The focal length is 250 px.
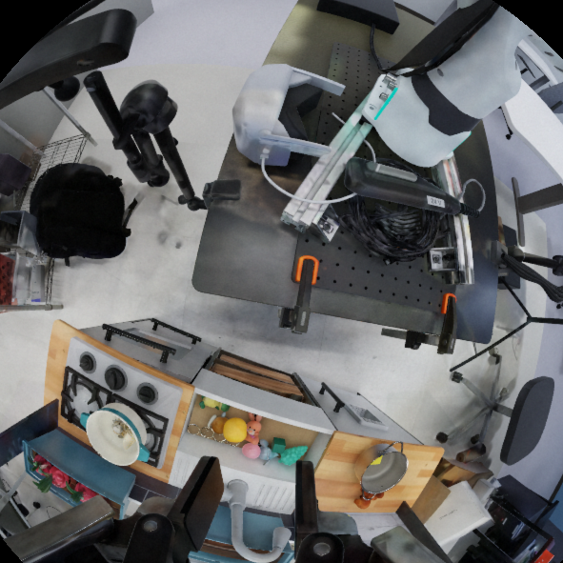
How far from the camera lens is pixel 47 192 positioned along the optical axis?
817 mm

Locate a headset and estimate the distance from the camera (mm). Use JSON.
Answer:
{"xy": [271, 116], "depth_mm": 297}

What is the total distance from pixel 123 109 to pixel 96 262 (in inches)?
43.64

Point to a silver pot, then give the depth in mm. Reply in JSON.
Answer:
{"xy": [370, 478], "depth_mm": 478}

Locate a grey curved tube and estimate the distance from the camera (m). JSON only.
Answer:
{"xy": [279, 541], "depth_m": 0.291}

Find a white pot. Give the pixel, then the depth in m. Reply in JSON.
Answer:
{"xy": [108, 443], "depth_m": 0.372}

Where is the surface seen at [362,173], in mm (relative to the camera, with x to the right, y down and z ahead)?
(105, -144, 305)

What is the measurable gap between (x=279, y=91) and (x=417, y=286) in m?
0.373

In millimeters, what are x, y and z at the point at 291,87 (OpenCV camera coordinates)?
(11, -312, 325)

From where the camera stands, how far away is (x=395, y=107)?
291mm

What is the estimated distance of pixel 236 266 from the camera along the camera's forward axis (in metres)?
0.361

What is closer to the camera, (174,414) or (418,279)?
(418,279)

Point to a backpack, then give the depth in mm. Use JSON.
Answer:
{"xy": [78, 203], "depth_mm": 844}

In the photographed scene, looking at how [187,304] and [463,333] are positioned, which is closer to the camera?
[463,333]

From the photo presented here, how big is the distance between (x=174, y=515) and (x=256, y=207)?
1.217ft

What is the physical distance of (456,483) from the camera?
34.00 inches

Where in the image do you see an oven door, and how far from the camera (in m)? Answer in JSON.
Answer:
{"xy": [153, 353], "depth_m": 0.552}

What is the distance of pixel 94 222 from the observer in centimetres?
86.3

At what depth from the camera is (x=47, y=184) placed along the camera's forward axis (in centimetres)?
82.7

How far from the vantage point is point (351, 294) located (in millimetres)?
377

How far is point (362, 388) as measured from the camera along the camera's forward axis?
1085 millimetres

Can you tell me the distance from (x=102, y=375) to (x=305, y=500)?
55.1 centimetres

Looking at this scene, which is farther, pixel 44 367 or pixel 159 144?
pixel 44 367
